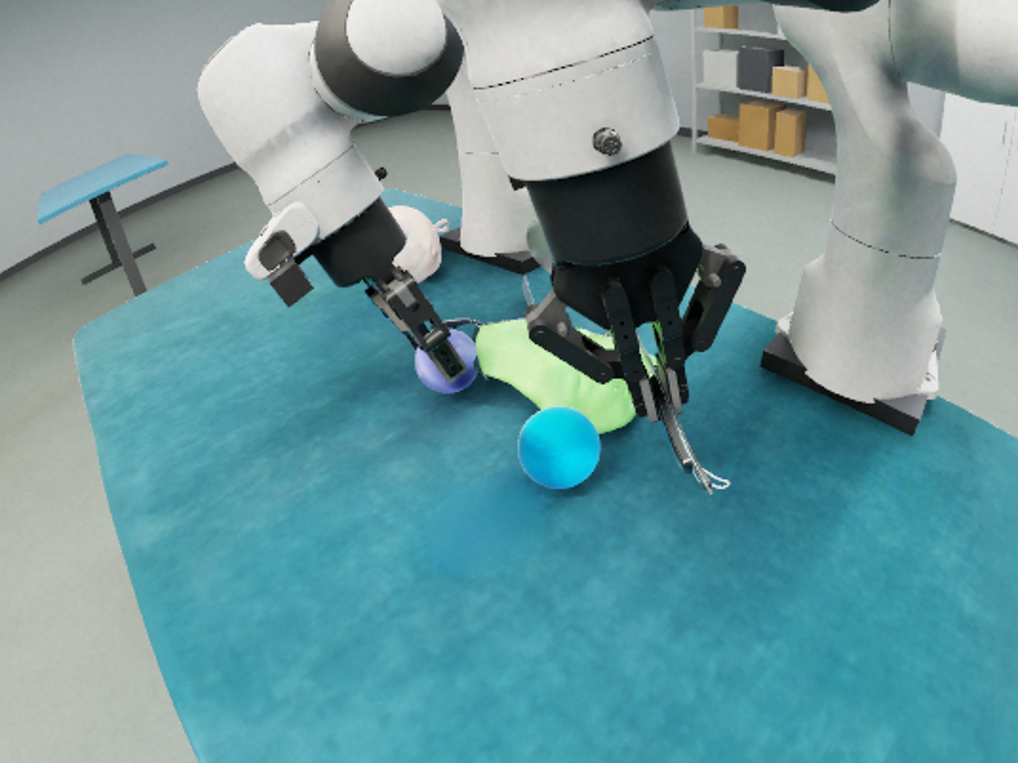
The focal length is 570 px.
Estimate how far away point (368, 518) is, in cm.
43.3
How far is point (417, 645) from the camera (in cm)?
34.1
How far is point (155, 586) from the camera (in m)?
0.392
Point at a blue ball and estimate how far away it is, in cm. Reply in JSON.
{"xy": [560, 440], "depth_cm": 39.6}
